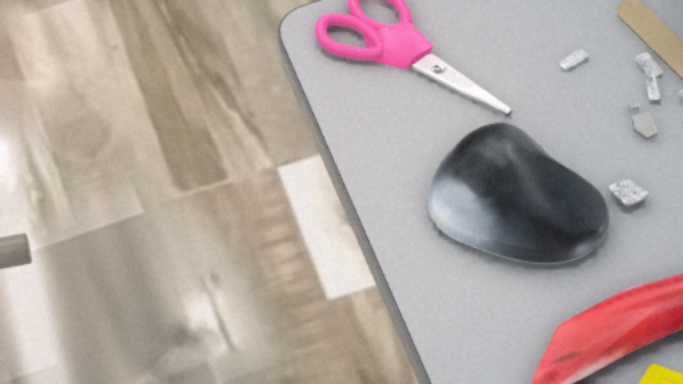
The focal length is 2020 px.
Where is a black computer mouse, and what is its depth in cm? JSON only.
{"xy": [544, 212], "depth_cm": 114.0}
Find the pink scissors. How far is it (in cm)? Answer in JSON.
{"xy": [402, 43], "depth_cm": 124.5}
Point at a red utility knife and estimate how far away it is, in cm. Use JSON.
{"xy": [586, 336], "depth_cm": 110.3}
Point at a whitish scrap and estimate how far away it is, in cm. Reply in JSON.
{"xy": [647, 66], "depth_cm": 123.1}
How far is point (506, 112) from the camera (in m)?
1.21
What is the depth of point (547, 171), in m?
1.15
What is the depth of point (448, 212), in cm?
115.6
